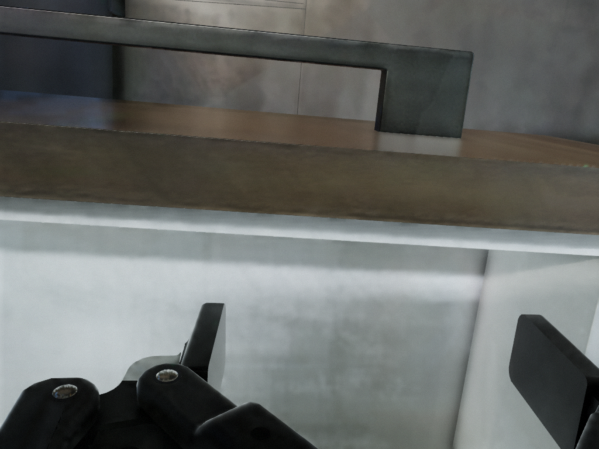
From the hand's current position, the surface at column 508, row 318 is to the right.
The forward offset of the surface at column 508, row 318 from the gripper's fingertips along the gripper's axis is 6.6 centimeters.
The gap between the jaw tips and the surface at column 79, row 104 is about 14.1 centimeters.
